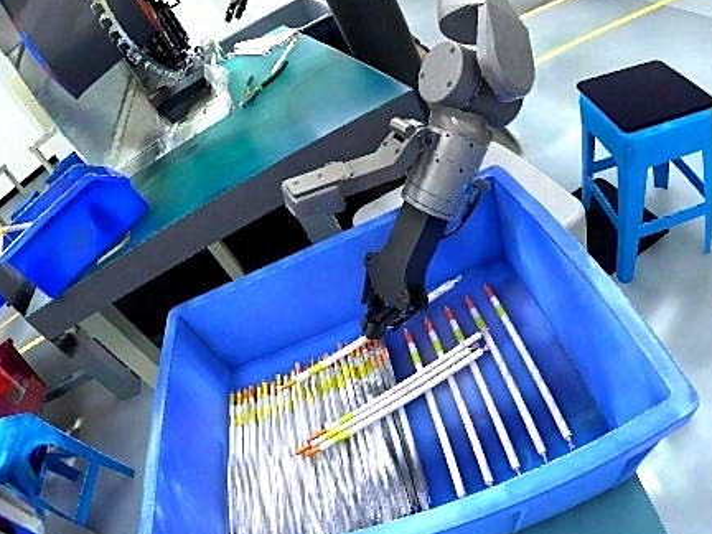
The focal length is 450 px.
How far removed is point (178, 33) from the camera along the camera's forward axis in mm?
625

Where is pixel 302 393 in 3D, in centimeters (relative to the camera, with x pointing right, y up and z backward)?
(-6.0, -14.8, -50.8)

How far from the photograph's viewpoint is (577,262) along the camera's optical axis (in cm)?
34.5

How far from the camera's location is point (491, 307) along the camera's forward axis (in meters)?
0.508

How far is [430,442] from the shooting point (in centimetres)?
42.1

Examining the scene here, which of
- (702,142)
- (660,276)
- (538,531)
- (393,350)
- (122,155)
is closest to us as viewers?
(538,531)

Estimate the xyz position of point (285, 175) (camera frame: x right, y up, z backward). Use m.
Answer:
(-0.069, 0.092, -0.438)

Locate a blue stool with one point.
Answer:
[27,462]

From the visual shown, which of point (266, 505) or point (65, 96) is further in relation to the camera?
point (65, 96)

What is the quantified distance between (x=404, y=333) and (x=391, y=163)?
0.243 m

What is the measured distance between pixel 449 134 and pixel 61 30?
40.4cm

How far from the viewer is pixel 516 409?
410 millimetres

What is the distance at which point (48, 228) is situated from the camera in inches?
15.56

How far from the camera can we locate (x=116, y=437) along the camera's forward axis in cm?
136.6

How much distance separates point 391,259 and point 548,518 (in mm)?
281

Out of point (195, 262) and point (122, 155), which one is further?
point (195, 262)

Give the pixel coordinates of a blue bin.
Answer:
[272, 325]

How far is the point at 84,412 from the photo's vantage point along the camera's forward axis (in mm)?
1523

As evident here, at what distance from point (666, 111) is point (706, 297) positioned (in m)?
0.482
